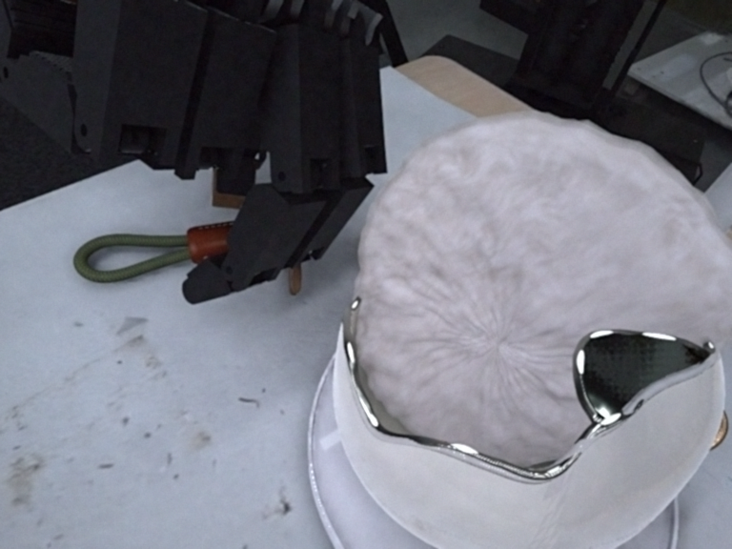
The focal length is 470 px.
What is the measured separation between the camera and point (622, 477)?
0.412 feet

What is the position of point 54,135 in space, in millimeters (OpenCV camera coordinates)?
(-98, -43, 148)

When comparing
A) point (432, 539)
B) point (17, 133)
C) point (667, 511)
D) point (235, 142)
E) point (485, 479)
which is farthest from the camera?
point (17, 133)

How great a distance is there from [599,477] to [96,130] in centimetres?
16.5

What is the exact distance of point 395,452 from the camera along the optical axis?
5.30 inches

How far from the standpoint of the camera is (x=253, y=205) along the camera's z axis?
0.190 m

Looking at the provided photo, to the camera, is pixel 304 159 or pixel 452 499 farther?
pixel 304 159

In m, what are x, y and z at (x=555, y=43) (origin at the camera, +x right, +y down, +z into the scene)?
(0.313, -0.383, 0.781)

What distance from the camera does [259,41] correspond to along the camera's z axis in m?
0.157

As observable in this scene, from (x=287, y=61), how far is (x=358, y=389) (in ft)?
0.379

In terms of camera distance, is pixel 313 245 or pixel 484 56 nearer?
pixel 313 245

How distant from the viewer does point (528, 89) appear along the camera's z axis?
0.863m

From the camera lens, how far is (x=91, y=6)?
0.410 feet

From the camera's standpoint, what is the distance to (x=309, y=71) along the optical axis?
170 mm

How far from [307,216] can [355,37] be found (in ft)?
0.247

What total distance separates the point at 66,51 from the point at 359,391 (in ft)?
0.523

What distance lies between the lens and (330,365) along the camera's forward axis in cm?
23.6
